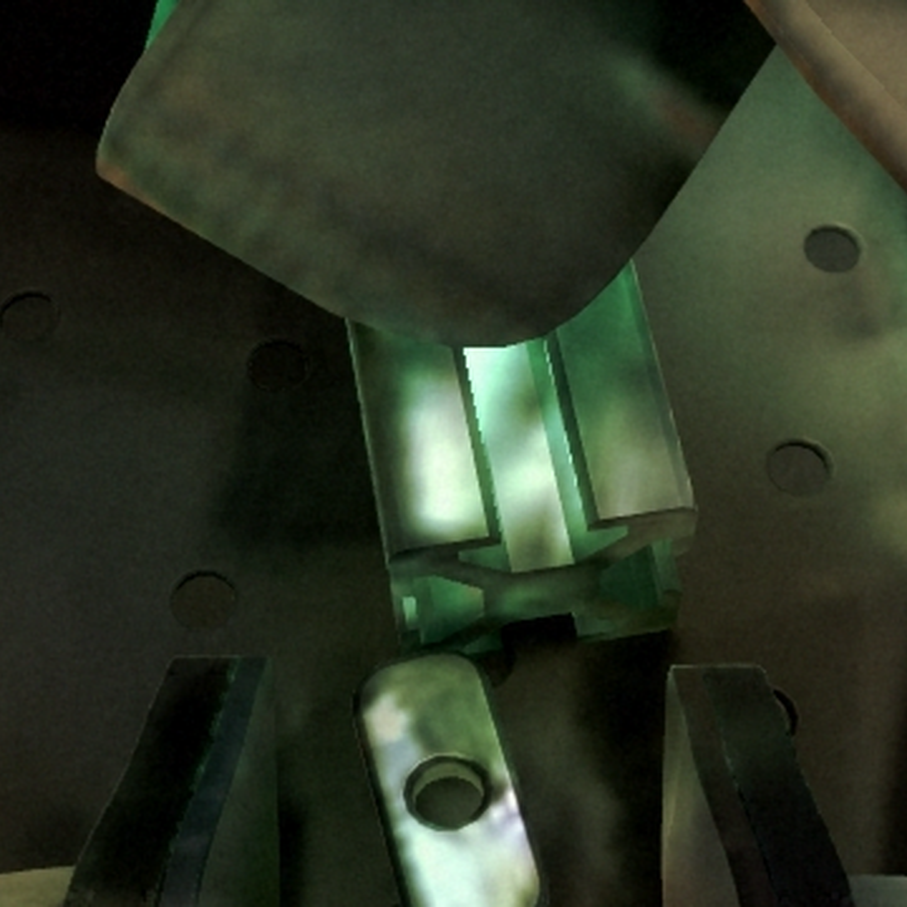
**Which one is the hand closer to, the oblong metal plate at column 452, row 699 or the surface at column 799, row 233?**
the oblong metal plate at column 452, row 699

